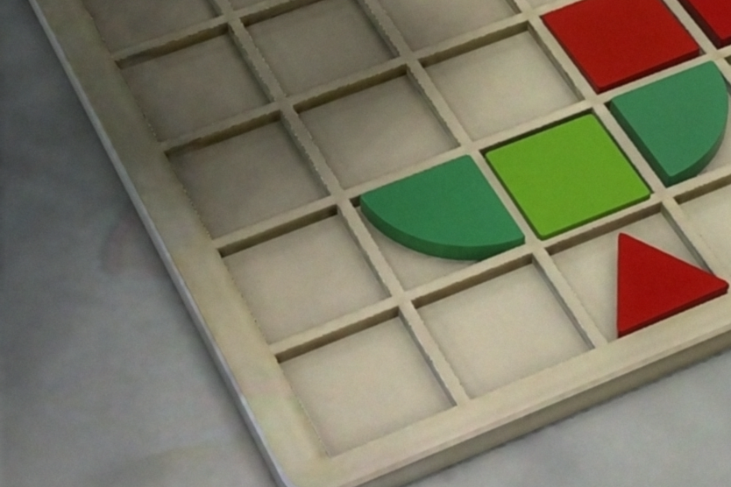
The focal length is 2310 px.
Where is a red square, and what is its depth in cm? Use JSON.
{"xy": [604, 40], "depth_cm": 49.1}
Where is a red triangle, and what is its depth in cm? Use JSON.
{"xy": [656, 293], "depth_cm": 44.2}
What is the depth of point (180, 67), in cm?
49.5
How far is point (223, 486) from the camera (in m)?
0.423
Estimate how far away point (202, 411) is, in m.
0.436
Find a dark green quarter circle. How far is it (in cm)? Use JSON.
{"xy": [454, 219], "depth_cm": 45.6}
